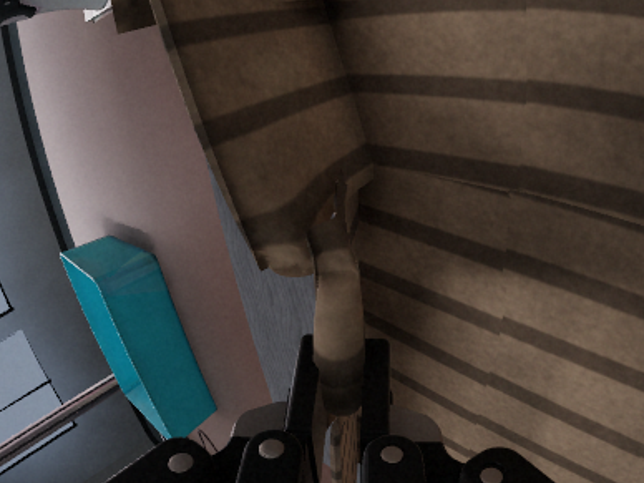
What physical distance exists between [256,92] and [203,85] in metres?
0.018

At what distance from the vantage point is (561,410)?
0.490 ft

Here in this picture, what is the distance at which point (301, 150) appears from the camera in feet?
0.449

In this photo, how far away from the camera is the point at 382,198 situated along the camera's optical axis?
0.569ft

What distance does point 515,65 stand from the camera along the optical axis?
116mm

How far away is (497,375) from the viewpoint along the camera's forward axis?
16.6 centimetres

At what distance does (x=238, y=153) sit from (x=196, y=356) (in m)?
0.670

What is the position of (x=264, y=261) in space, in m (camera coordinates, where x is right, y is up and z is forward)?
(-0.015, -0.005, 0.122)

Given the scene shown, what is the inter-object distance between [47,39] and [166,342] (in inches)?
23.20

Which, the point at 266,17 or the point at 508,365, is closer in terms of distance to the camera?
the point at 266,17

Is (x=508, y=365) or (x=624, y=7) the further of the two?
(x=508, y=365)

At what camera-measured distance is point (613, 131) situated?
0.104 meters

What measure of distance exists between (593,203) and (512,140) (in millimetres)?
29

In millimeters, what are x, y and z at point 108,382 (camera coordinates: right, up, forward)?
(-628, -401, 1261)

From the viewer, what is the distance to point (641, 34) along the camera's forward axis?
0.088 metres

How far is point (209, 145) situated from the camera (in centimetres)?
11.2

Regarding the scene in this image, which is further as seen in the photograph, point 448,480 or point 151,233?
point 151,233
